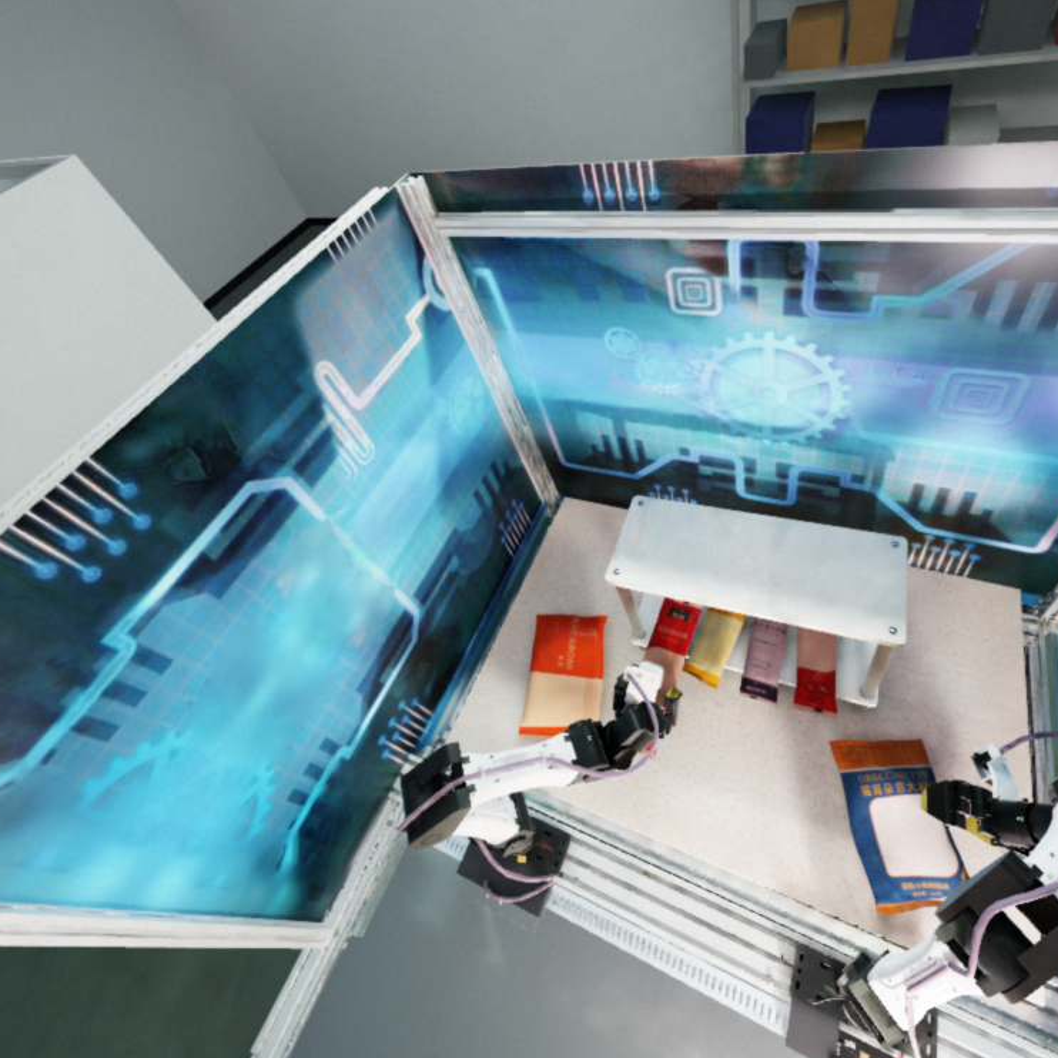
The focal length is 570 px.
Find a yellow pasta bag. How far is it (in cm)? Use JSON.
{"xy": [716, 655], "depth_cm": 118.7}
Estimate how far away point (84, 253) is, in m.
1.373
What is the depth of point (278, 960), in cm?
171.6
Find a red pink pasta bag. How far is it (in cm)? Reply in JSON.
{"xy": [823, 687], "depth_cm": 110.5}
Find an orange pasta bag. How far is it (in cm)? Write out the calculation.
Location: (556, 702)
Opposite edges: (529, 671), (602, 679)
Apparent size = sqrt((602 - 529)**2 + (679 - 671)**2) = 73 px
Real size ~ 16.6 cm
Depth = focal length * real size / apparent size = 570 * 16.6 / 73 = 129.6 cm
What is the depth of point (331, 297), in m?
0.896
